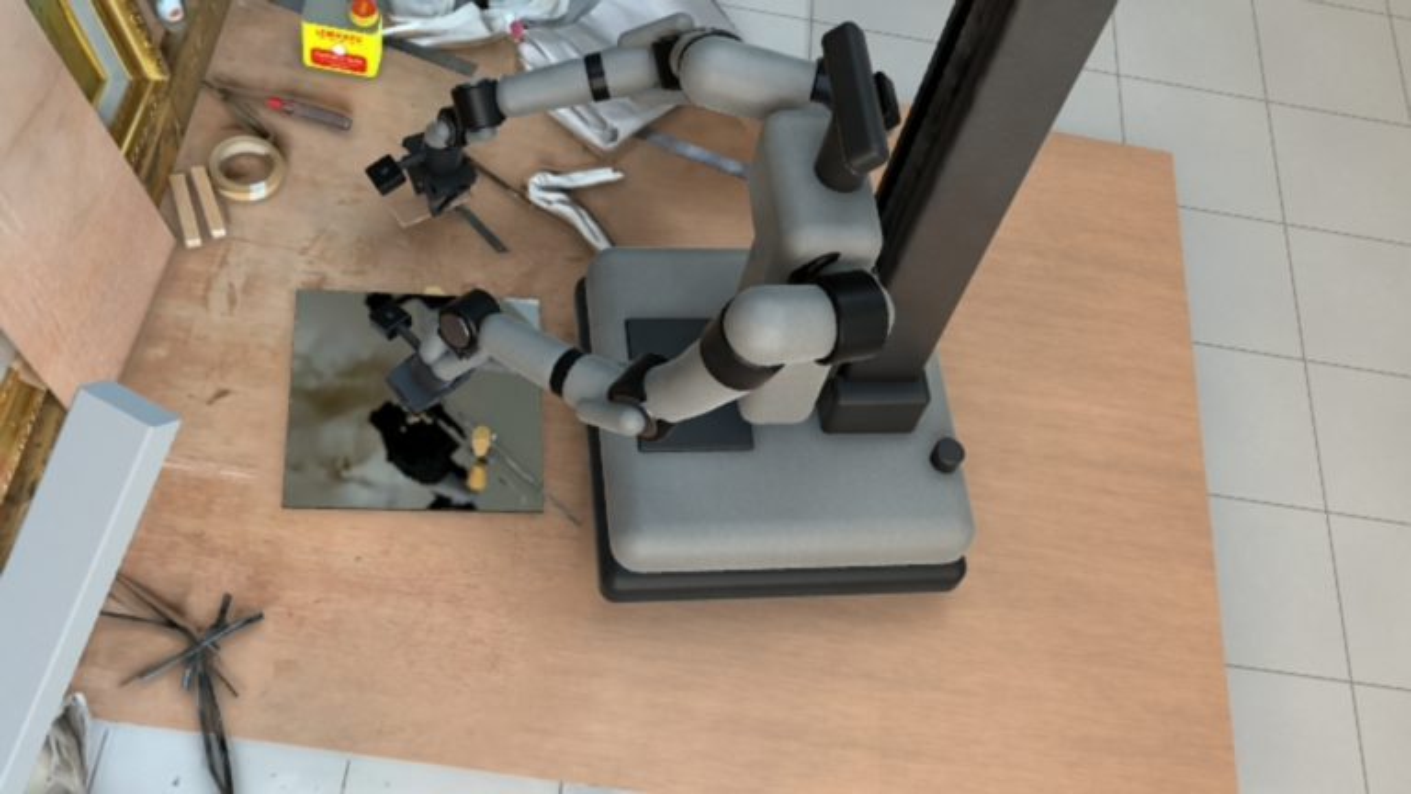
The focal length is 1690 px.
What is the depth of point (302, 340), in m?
2.35
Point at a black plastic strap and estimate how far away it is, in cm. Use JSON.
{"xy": [201, 682], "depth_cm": 206.1}
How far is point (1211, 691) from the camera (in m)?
2.31
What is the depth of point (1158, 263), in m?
2.70
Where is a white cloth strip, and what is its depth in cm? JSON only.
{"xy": [572, 208], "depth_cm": 252.5}
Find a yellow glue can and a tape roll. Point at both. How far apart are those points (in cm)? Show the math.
Yellow glue can: pixel (338, 34), depth ≈ 253.8 cm
Tape roll: pixel (223, 151), depth ≈ 247.0 cm
Gap in the image plane ≈ 24.2 cm
Depth gap = 253.8 − 247.0 = 6.8 cm
Total distance = √(gap in the image plane² + depth gap²) = √(24.2² + 6.8²) = 25.1 cm
